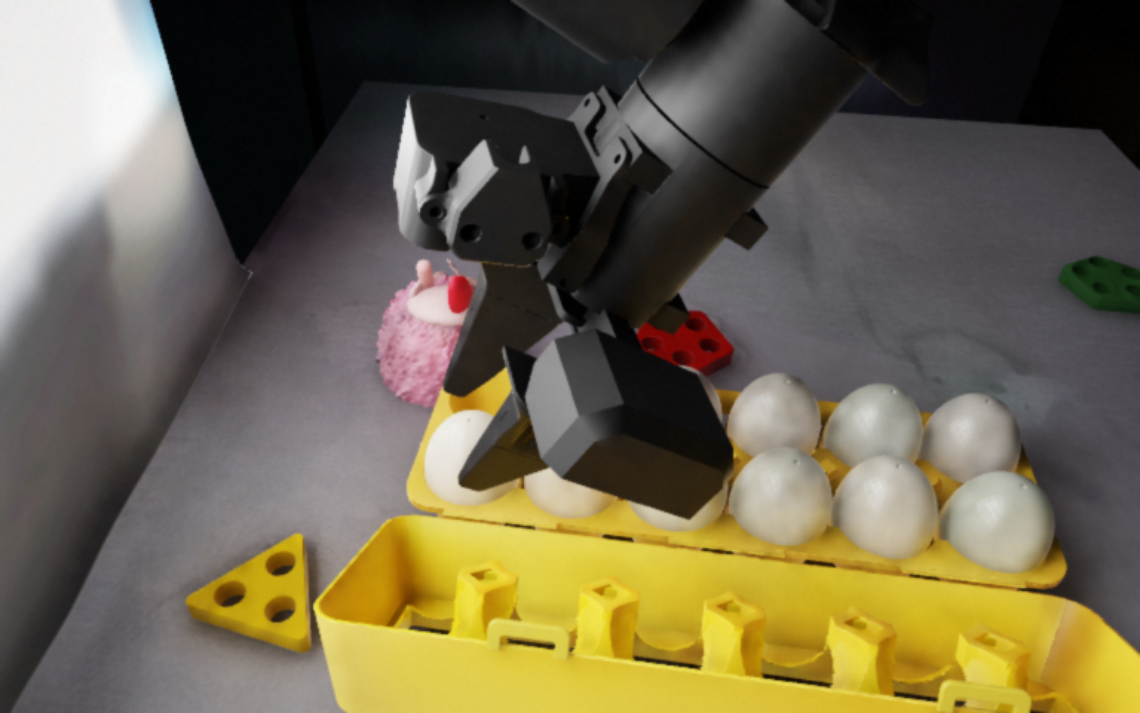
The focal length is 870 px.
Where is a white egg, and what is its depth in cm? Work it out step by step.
Location: (783, 476)
Edges: (734, 479), (830, 511)
Size in pixels = sqrt((830 - 734)**2 + (511 - 479)**2) = 101 px
Actual size ~ 3.9 cm
Depth = focal length * actual size / size in pixels = 870 * 3.9 / 101 = 33.6 cm
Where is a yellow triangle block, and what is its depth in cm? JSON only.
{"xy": [285, 587], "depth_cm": 34.5}
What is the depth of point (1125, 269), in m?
0.54
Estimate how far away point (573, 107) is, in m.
0.72
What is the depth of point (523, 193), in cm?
23.9
